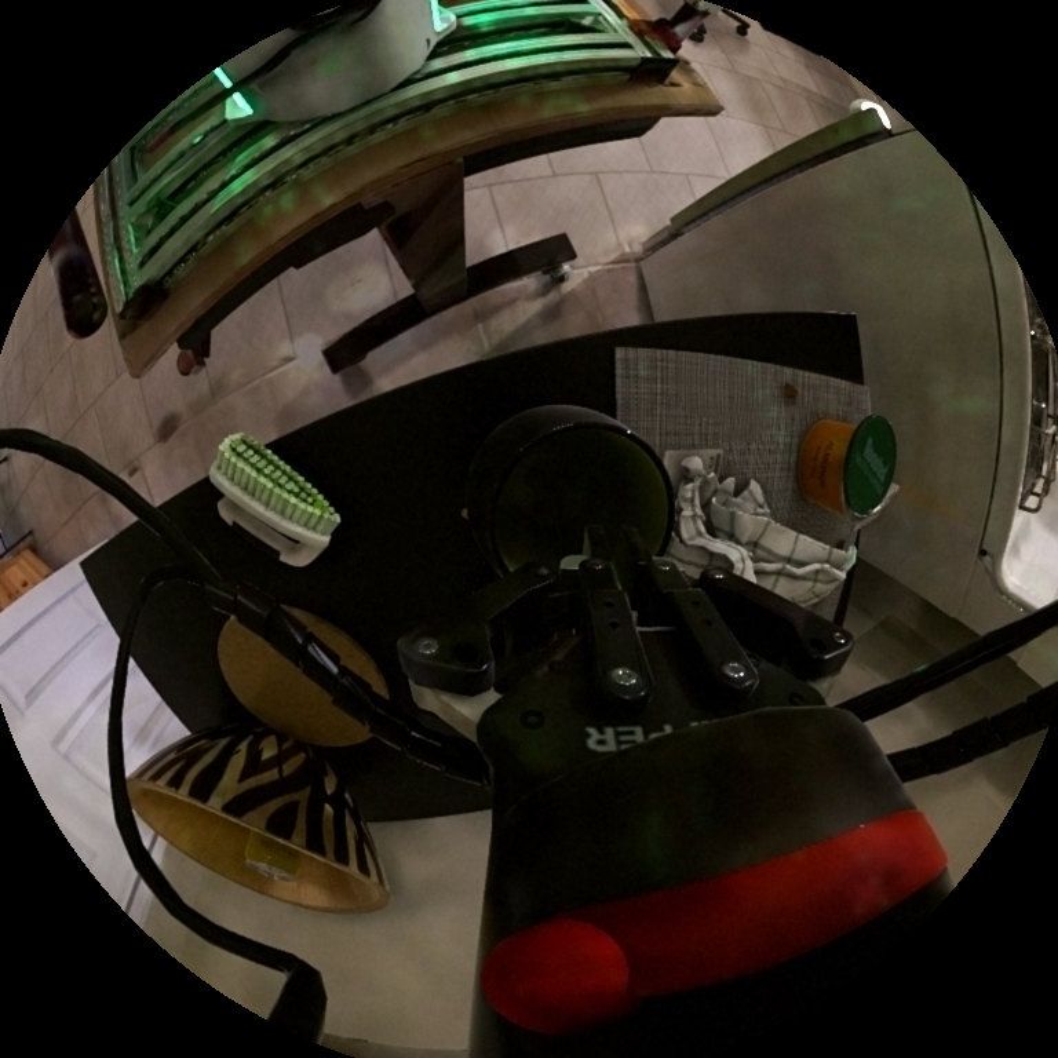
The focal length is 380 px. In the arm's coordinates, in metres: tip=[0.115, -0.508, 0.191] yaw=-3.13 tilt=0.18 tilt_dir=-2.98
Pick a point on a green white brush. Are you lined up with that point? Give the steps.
Green white brush: at (251, 475)
Going straight down, the gripper lands at: (559, 488)
Error right in the picture ≈ -0.206 m
Error up in the picture ≈ 0.022 m
Picture right, in the arm's axes = (cos(yaw), sin(yaw)) = (cos(-3.13), sin(-3.13)) = (-1.000, -0.012)
Picture up, in the arm's axes = (-sin(yaw), cos(yaw)) = (0.012, -1.000)
Move = error right · picture right + error up · picture up = -0.206 · (-1.000, -0.012) + 0.022 · (0.012, -1.000) = (0.206, -0.020) m
Target = tip + move = (0.115, -0.508) + (0.206, -0.020) = (0.321, -0.528) m
Length of the move = √(0.206² + (-0.020)²) = 0.207 m
Lined up (within 0.02 m)? 0.207 ≥ 0.02, so no
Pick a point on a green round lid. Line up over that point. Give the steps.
Green round lid: at (879, 447)
Going straight down, the gripper lands at: (559, 488)
Error right in the picture ≈ 0.271 m
Error up in the picture ≈ 0.060 m
Picture right, in the arm's axes = (cos(yaw), sin(yaw)) = (cos(-3.13), sin(-3.13)) = (-1.000, -0.012)
Picture up, in the arm's axes = (-sin(yaw), cos(yaw)) = (0.012, -1.000)
Move = error right · picture right + error up · picture up = 0.271 · (-1.000, -0.012) + 0.060 · (0.012, -1.000) = (-0.270, -0.063) m
Target = tip + move = (0.115, -0.508) + (-0.270, -0.063) = (-0.155, -0.571) m
Length of the move = √((-0.270)² + (-0.063)²) = 0.277 m
Lined up before the move (within 0.02 m)? 0.277 ≥ 0.02, so no
